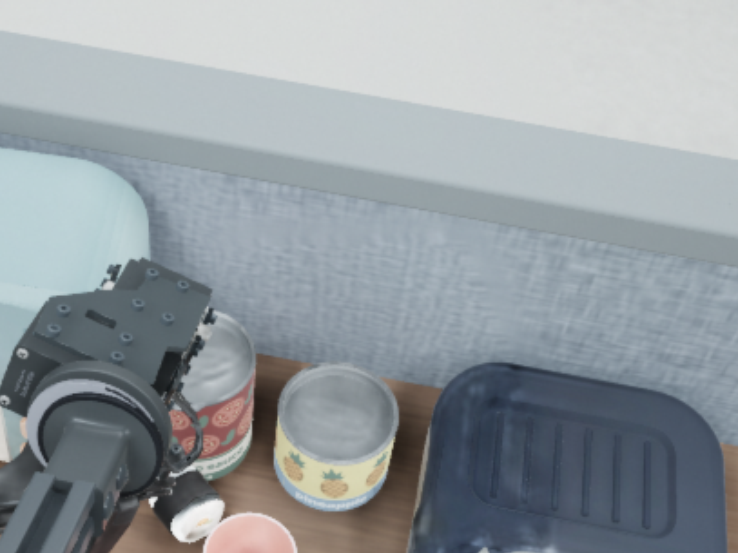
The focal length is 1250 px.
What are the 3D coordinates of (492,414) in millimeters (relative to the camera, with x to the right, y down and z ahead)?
(68, 76, 693)

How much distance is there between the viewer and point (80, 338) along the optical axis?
422 millimetres

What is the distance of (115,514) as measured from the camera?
56.3 cm

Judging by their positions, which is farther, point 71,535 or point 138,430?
point 138,430

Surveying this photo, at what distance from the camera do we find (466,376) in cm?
70.3

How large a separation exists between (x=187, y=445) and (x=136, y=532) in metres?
0.057

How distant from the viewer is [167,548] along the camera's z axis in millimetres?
667

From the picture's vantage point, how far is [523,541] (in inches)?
25.27

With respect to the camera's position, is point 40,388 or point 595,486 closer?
point 40,388

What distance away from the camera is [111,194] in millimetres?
623

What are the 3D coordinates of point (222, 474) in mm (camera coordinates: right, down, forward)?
(-82, 110, 695)

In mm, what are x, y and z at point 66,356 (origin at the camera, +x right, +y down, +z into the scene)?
(-102, 27, 415)

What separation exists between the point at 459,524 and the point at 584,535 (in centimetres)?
6.4

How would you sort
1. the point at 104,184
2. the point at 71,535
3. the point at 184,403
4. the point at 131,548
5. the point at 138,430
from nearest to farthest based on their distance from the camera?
1. the point at 71,535
2. the point at 138,430
3. the point at 184,403
4. the point at 104,184
5. the point at 131,548

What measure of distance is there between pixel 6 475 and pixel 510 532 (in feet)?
0.849

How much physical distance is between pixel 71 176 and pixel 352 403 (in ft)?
0.646

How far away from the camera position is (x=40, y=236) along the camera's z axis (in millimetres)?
592

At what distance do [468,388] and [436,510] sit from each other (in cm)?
7.9

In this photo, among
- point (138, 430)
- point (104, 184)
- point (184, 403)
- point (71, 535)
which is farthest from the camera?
point (104, 184)

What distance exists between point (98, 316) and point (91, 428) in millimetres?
48

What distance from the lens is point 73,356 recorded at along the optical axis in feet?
1.367

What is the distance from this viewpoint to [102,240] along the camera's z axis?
1.985 ft

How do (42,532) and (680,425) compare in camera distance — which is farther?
(680,425)
